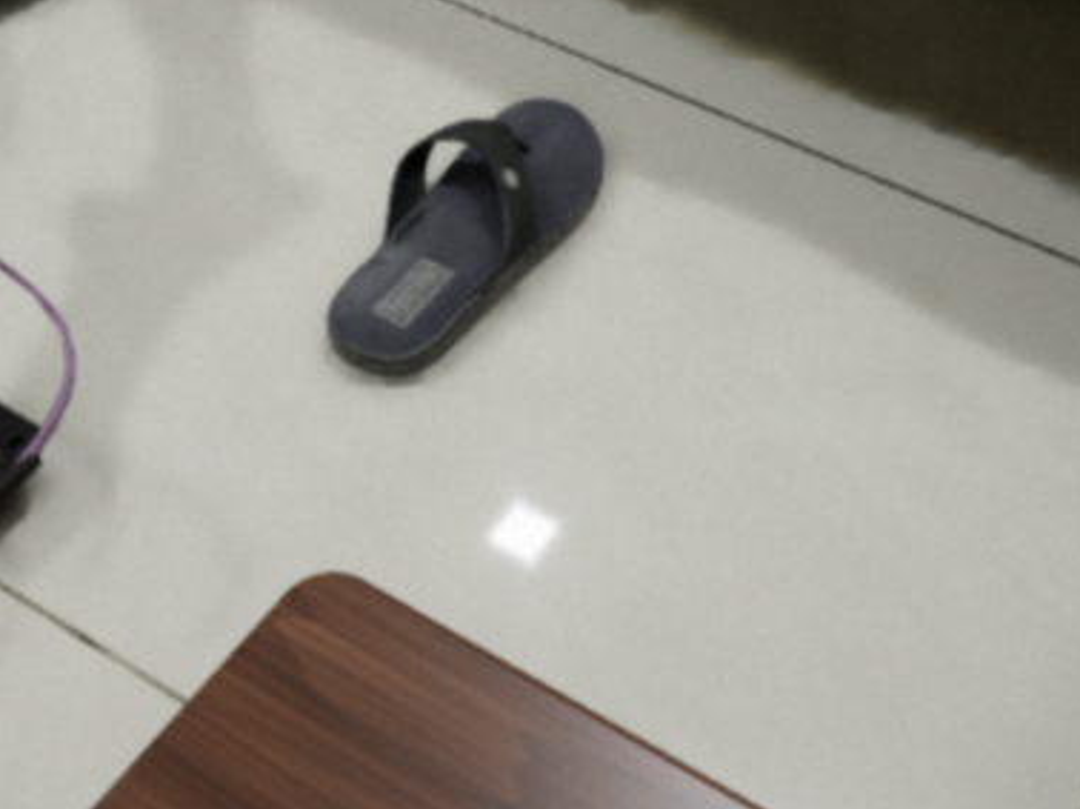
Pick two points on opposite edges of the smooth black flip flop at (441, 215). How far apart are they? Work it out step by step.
Actual size: about 11.8 cm
Opposite edges: (397, 168), (511, 288)
Apparent size = sqrt((511 - 397)^2 + (288 - 168)^2) = 166 px
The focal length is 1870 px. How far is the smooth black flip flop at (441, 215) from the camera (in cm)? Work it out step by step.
Depth = focal length * actual size / apparent size = 1870 * 11.8 / 166 = 132.9 cm
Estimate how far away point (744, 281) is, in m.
1.261
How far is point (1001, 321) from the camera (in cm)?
123.7
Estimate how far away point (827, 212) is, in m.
1.308
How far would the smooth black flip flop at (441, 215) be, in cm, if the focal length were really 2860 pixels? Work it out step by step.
Depth = focal length * actual size / apparent size = 2860 * 11.8 / 166 = 203.3 cm
